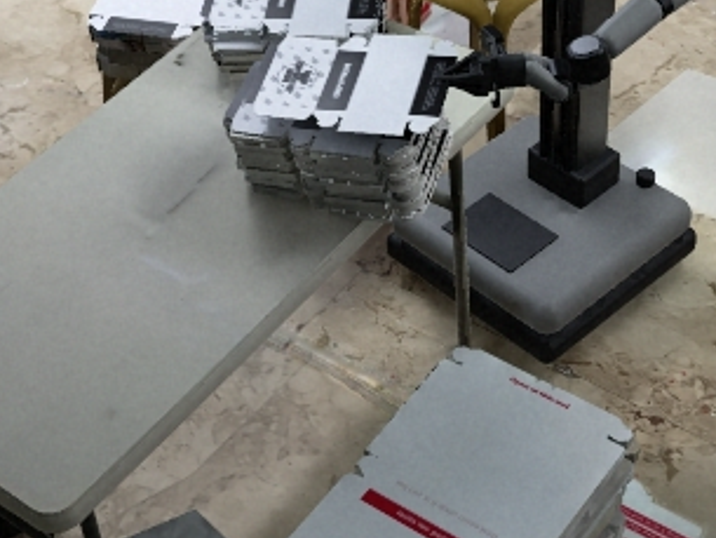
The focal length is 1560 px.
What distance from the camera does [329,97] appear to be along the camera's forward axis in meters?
2.552

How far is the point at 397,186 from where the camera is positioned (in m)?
2.545

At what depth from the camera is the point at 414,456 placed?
2.784 m

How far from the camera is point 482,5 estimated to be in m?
3.545

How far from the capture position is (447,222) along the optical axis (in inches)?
133.37

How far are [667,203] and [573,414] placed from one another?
73.6cm

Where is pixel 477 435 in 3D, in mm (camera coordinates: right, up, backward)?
(210, -294, -2810)

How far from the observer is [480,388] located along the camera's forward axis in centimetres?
288.5

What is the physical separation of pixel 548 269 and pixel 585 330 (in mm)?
152

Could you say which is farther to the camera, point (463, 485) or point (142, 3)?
point (142, 3)

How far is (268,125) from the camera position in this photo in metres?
2.588

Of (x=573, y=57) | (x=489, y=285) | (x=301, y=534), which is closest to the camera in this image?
(x=573, y=57)

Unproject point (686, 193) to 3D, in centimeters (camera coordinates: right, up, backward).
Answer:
(75.6, 17.5, -368.2)

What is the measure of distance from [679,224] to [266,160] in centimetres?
113.8

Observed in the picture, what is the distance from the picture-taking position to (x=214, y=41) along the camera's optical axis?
2.873 metres

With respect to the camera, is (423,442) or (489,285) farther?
(489,285)

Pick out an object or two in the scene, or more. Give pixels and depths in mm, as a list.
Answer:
- flattened cardboard box (374,95): 2545 mm

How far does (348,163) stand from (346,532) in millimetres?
636
